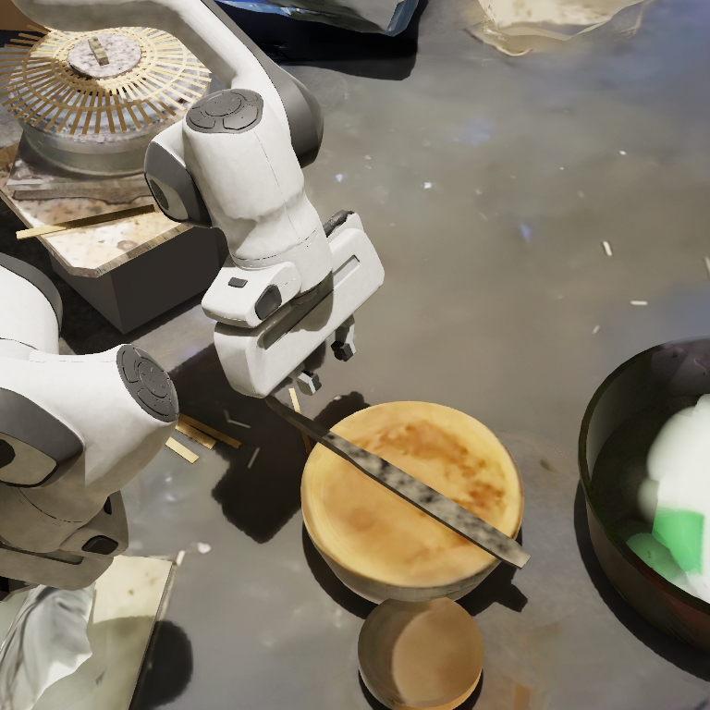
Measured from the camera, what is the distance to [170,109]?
127.4 cm

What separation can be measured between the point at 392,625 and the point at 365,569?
0.06m

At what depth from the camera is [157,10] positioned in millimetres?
1085

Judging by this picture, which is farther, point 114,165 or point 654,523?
point 114,165

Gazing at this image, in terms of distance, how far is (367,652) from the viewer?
43.41 inches

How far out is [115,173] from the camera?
132.4 cm

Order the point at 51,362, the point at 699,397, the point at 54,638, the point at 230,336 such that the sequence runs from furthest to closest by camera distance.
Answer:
the point at 699,397 > the point at 54,638 > the point at 230,336 > the point at 51,362

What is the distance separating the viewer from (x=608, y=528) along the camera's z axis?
3.617ft

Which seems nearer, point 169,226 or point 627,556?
point 627,556

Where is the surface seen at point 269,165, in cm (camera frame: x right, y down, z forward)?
(-7.3, -16.2, 97.0)

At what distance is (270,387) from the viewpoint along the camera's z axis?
105.4 centimetres

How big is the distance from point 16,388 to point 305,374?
1.162ft

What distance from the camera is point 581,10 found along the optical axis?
179.5 centimetres

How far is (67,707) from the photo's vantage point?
1.10 m

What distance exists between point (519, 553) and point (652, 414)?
10.65 inches

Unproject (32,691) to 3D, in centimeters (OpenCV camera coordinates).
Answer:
(-30.5, 31.9, 107.9)

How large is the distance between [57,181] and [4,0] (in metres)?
0.67
